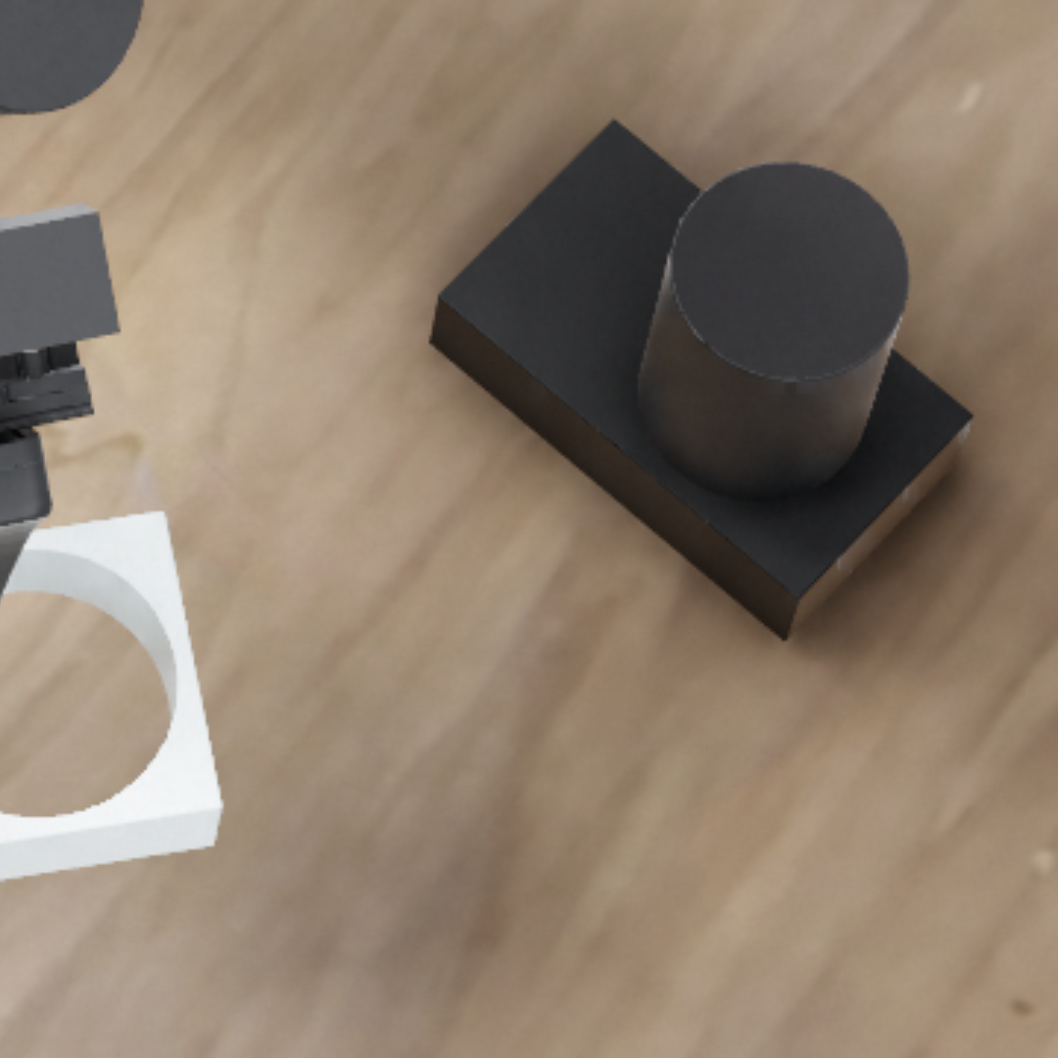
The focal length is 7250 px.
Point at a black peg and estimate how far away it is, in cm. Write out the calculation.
Location: (724, 324)
Edge pixels: (549, 184), (922, 498)
Apparent size = √((922 - 549)² + (498 - 184)²) = 488 px
True size ≈ 11.9 cm
Depth = focal length · true size / apparent size = 7250 · 11.9 / 488 = 176.8 cm
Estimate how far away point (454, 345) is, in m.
1.776
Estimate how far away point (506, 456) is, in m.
1.777
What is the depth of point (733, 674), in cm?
175.7
